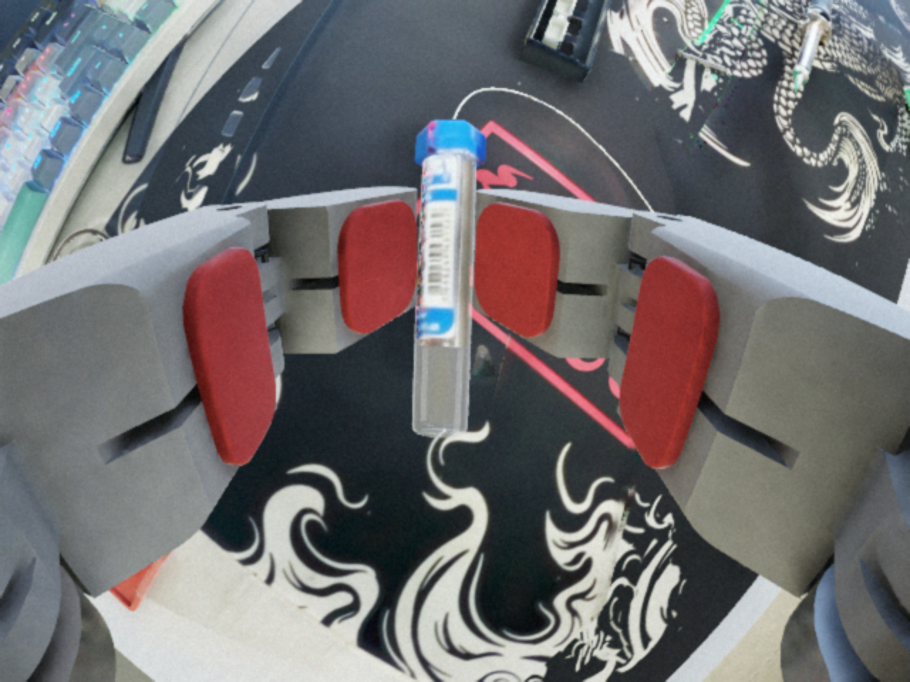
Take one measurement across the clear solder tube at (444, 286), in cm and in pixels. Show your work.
Physical size ≈ 8.6 cm
Edge pixels: (439, 437), (449, 153)
Size in pixels = √((449 − 439)² + (437 − 153)²) = 284 px
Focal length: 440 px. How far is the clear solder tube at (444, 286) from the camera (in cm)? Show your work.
Depth = focal length × physical size / size in pixels = 440 × 8.6 / 284 = 13.3 cm
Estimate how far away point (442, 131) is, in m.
0.126
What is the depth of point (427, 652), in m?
0.178
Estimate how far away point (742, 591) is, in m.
0.188
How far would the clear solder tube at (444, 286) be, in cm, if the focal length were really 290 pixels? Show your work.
Depth = focal length × physical size / size in pixels = 290 × 8.6 / 284 = 8.8 cm
